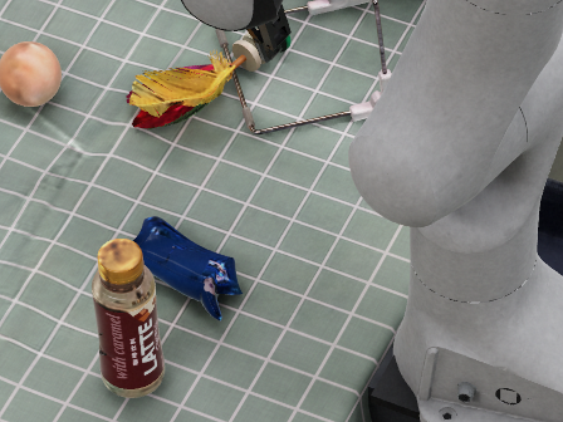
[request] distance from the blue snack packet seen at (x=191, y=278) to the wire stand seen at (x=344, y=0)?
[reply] 0.39 m.
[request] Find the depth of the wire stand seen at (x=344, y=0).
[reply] 3.29 m.
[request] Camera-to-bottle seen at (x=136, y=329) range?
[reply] 2.93 m.
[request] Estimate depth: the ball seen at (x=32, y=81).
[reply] 3.19 m.
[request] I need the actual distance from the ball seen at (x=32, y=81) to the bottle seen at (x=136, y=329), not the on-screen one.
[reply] 0.37 m.
